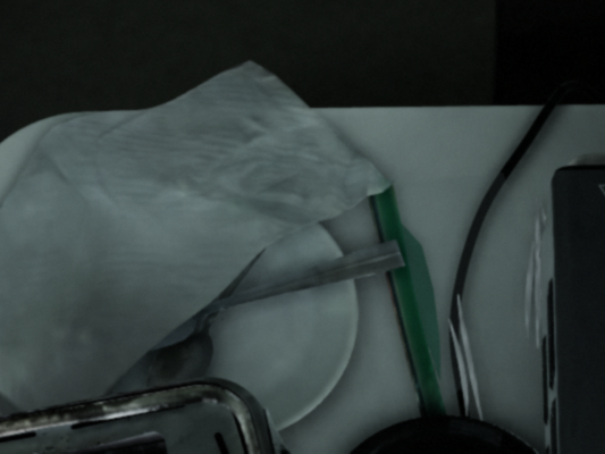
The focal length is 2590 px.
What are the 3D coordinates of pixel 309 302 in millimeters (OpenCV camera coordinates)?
(4, 47, 1624)

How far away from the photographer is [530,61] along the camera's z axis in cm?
217.1

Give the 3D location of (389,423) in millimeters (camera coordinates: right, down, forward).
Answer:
(54, 122, 1597)

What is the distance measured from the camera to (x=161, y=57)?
2559mm

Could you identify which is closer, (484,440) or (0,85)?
(484,440)

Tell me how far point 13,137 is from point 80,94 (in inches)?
33.73

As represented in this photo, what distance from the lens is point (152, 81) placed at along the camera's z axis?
254.8cm

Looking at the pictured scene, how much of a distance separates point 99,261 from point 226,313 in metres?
0.086

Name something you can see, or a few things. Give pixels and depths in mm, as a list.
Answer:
- black power cord (557,93): 1679 mm
- grey metal utensil (333,268): 1617 mm
- white sheet (99,176): 1649 mm

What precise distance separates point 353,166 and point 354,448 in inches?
7.65

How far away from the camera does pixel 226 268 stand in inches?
63.04

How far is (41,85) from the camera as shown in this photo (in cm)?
255.2

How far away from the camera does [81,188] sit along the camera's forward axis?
5.403ft

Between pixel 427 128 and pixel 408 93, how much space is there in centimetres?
85.1

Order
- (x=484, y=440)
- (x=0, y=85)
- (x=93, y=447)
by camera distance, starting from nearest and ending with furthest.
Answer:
1. (x=93, y=447)
2. (x=484, y=440)
3. (x=0, y=85)

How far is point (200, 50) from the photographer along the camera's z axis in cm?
255.9

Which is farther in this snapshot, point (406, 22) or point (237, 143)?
point (406, 22)

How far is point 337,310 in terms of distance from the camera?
1.614 metres
